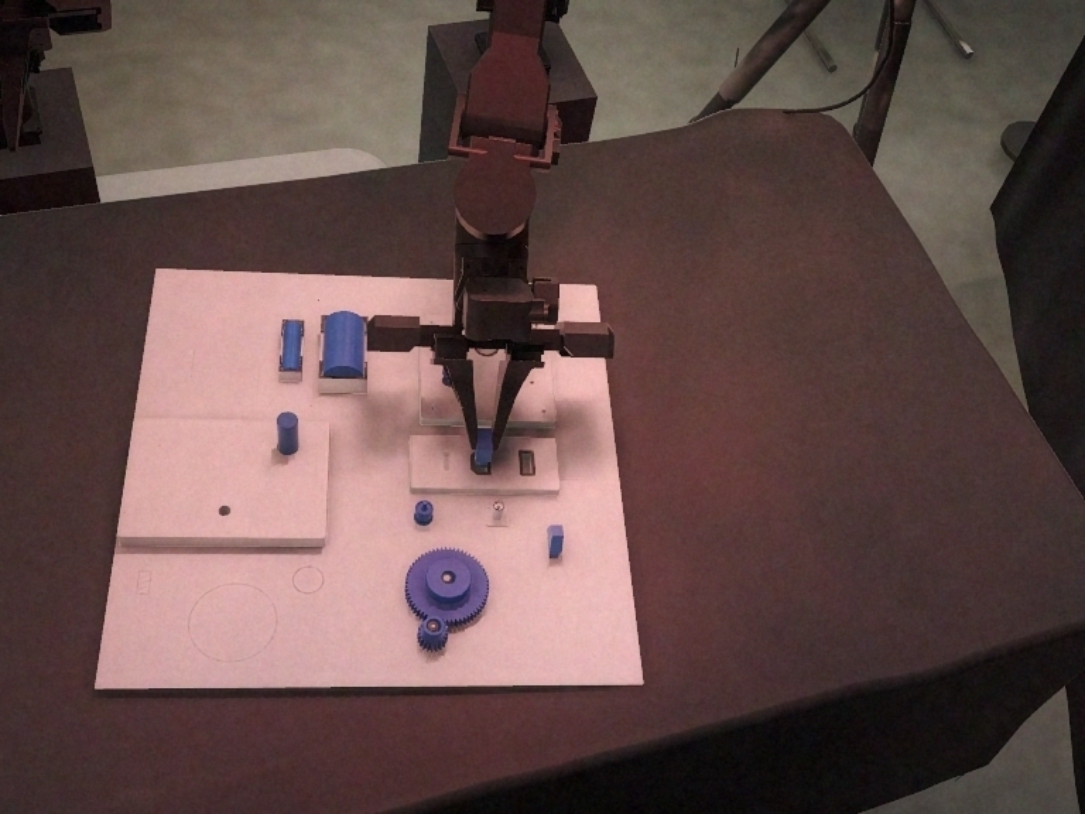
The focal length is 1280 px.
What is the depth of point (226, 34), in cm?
242.0
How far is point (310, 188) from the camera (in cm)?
118.8
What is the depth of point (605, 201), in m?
1.227
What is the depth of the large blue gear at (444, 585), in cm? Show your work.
Real size ≈ 6.2 cm
Endpoints: (406, 575), (487, 597)
Apparent size = sqrt((487 - 406)^2 + (597 - 575)^2) = 84 px
Distance = focal length * real size / apparent size = 1280 * 6.2 / 84 = 94.5 cm
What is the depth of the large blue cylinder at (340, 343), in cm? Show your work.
Real size ≈ 3.3 cm
Endpoints: (323, 343), (364, 344)
Apparent size = sqrt((364 - 323)^2 + (344 - 343)^2) = 41 px
Distance = focal length * real size / apparent size = 1280 * 3.3 / 41 = 103.0 cm
